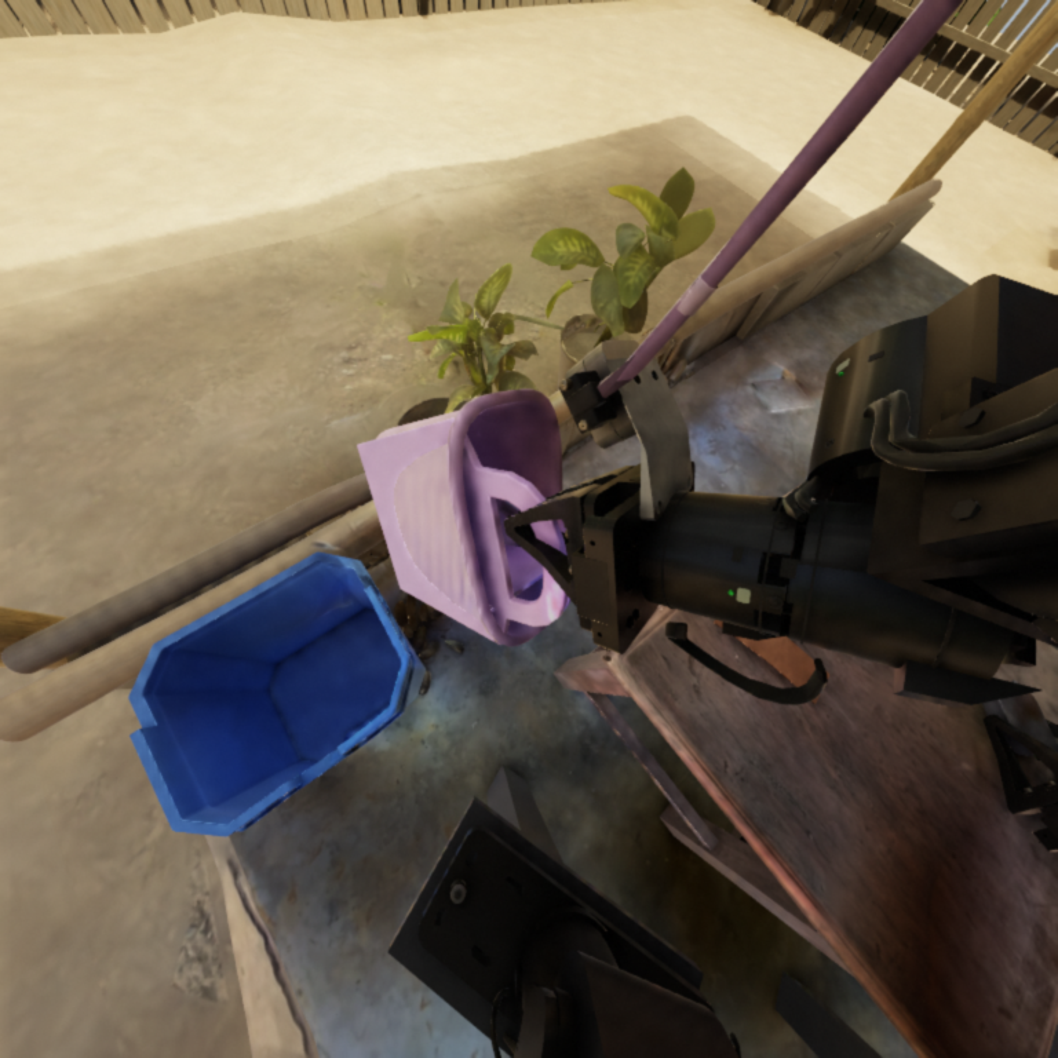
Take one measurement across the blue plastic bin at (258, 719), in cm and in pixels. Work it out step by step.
True span ≈ 28.3 cm
Opposite edges: (215, 609), (315, 778)
Apparent span = √((315 - 215)² + (778 - 609)²) = 196 px
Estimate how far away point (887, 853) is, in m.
0.32
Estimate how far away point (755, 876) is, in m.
0.49
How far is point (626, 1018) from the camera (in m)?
0.15
